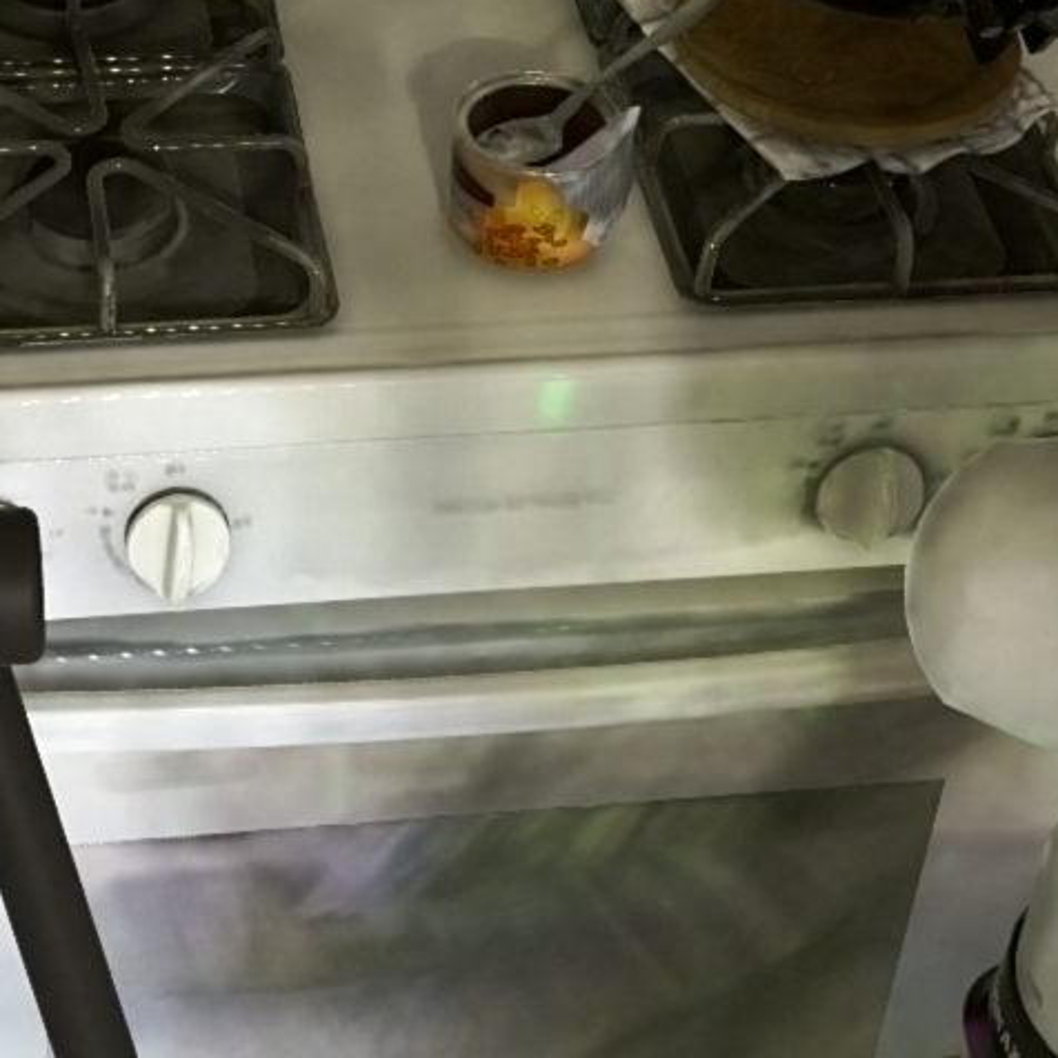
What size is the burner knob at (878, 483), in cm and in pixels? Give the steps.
Actual size ≈ 5.3 cm
Edges: (831, 532), (907, 455)
Size in the image = sqrt((907 - 831)^2 + (532 - 455)^2) = 108 px
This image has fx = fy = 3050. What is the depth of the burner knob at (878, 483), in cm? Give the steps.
Distance = focal length * actual size / size in the image = 3050 * 5.3 / 108 = 149.7 cm
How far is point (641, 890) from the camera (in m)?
1.647
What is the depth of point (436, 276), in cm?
150.9
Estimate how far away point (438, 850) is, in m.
1.604
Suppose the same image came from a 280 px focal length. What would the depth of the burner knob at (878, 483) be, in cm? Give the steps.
Distance = focal length * actual size / size in the image = 280 * 5.3 / 108 = 13.7 cm
